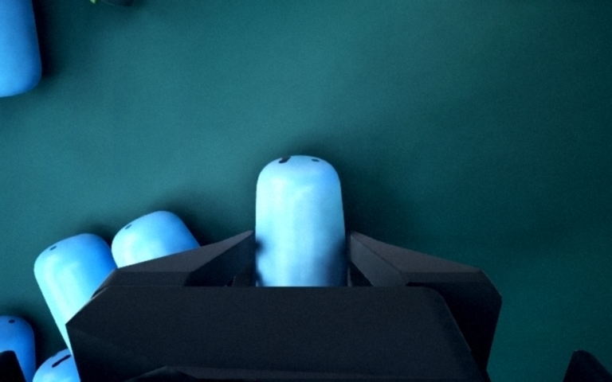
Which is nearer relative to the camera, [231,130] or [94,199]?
[231,130]

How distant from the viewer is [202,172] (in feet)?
0.55

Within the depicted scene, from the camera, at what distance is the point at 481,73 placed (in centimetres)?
13.3

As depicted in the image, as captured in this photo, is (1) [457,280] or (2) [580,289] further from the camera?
(2) [580,289]

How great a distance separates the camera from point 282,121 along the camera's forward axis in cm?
15.2

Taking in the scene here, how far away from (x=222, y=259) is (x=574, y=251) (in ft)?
0.46

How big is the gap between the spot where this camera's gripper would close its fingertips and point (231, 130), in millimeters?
57

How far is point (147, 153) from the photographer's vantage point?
0.551ft

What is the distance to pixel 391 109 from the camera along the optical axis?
143 mm

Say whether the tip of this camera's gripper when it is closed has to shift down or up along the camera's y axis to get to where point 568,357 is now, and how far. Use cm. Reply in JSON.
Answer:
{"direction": "down", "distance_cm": 5.3}

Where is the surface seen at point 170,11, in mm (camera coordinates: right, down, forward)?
(-52, -69, 144)

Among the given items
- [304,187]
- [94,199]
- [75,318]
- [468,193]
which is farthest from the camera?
[94,199]

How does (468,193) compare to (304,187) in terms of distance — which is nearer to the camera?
(304,187)

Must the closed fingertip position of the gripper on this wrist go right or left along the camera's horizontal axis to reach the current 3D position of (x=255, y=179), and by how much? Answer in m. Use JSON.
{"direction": "left", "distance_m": 0.020}

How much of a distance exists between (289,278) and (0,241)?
17.5 cm

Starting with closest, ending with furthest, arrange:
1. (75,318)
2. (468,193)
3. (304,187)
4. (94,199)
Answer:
(75,318)
(304,187)
(468,193)
(94,199)

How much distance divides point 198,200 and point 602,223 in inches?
6.56

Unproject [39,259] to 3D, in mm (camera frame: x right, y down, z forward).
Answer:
(-118, 30, 165)

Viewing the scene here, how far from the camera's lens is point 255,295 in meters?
0.07

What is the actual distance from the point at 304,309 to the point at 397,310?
17 mm

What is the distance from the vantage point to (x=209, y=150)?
0.533 ft

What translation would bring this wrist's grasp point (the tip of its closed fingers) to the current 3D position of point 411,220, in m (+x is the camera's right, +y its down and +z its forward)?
(0.046, -0.010, 0.003)

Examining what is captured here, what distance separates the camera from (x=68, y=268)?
0.16m

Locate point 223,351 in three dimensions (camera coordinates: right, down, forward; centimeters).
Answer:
(-1.4, 2.7, 6.3)

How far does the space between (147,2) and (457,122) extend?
0.13 meters

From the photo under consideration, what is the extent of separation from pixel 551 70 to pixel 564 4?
0.067ft

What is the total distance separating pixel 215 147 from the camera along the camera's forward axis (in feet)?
0.53
